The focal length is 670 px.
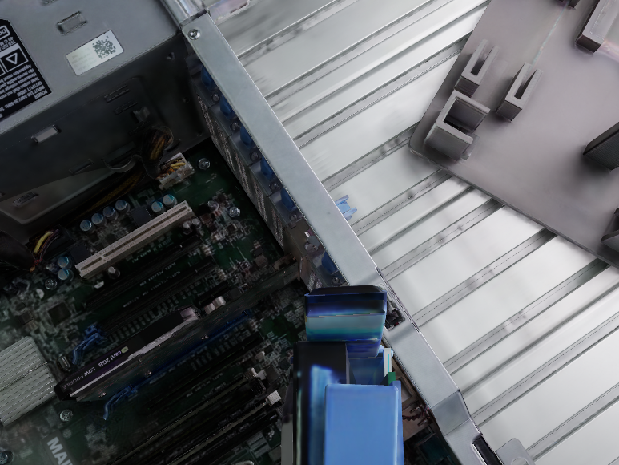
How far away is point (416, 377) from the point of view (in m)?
0.308

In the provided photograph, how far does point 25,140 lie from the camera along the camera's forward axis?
350 millimetres

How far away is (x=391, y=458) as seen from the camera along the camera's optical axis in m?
0.127

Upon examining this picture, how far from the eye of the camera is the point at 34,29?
1.113 feet

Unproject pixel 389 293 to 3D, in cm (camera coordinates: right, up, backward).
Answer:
(3.8, -2.9, -31.5)

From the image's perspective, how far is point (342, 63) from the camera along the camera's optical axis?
1.760 feet

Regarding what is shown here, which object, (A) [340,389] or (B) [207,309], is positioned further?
(B) [207,309]

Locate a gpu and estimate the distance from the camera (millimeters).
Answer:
(135, 360), 396 millimeters

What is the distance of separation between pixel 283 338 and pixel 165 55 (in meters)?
0.203

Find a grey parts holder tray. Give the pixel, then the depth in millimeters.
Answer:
(592, 60), 522 millimeters

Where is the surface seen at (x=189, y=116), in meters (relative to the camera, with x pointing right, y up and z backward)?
(-0.079, 0.076, -0.439)

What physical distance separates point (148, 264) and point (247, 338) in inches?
3.29

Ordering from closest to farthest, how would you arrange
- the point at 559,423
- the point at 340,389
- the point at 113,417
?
the point at 340,389
the point at 113,417
the point at 559,423

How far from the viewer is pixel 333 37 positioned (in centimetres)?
52.7

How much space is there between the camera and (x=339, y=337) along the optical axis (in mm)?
141

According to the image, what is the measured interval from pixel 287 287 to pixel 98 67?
0.198 meters

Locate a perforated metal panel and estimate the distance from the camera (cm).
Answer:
(255, 168), 36.7 cm

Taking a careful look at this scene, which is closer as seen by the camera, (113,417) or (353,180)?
(113,417)

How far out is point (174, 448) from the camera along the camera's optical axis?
436mm

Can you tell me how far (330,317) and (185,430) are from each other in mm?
343
